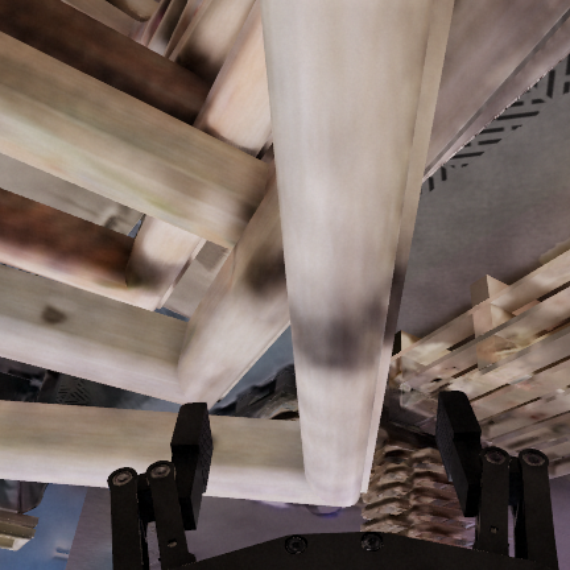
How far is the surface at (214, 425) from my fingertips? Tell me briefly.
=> Distance is 6.5in.
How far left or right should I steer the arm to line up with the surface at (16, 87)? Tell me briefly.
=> Probably 4.5in left.
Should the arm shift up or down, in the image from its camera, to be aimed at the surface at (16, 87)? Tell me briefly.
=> Shift up, then it points at the surface at (16, 87).
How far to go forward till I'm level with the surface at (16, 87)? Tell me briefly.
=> 3.9in or so.
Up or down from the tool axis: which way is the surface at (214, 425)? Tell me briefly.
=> It's down in the gripper's frame.
